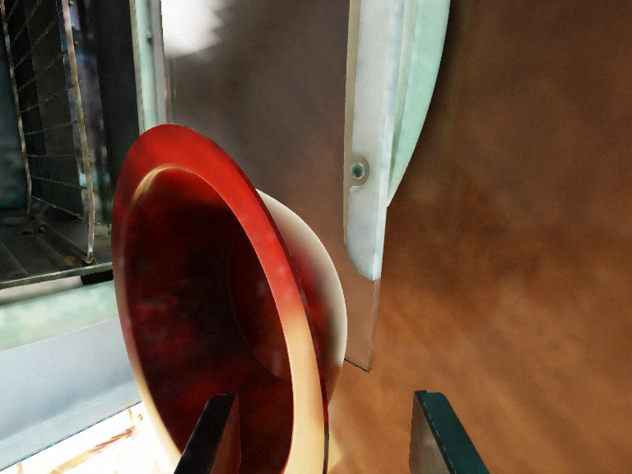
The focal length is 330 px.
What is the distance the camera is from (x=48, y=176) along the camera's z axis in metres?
0.346

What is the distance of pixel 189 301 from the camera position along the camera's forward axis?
6.95 inches

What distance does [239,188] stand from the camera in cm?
8.1

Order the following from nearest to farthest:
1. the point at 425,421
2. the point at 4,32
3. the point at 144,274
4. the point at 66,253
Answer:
1. the point at 425,421
2. the point at 144,274
3. the point at 66,253
4. the point at 4,32

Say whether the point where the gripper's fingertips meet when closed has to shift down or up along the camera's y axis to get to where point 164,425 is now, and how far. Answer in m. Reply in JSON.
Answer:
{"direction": "down", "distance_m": 0.041}

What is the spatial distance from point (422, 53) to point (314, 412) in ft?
0.374

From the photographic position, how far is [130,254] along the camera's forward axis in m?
0.157

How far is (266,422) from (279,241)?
0.107 meters

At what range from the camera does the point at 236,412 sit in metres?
0.074

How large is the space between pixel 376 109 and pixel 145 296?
0.466 ft

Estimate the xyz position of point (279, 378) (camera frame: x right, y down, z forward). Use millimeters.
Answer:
(-18, 69, 158)

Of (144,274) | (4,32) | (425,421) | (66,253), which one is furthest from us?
(4,32)

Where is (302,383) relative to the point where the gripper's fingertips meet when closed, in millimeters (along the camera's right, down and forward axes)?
(-6, -11, -4)

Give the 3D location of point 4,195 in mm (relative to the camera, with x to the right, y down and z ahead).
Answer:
(-322, -43, 338)

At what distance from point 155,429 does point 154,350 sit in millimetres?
36

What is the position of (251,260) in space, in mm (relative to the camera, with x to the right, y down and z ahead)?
(-32, 12, 160)

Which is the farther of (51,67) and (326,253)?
(51,67)

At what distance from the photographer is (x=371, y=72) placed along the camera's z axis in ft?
0.334

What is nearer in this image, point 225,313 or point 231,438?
point 231,438

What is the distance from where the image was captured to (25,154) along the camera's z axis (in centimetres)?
33.1

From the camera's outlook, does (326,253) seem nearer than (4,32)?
Yes

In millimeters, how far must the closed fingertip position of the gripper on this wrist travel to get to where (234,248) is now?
109

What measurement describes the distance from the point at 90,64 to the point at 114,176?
0.089 meters

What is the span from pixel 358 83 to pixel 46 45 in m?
0.385

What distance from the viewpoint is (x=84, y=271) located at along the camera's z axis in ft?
0.694

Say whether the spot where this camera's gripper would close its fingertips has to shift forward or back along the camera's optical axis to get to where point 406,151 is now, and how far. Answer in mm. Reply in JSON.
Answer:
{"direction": "forward", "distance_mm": 41}

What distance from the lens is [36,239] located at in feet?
0.882
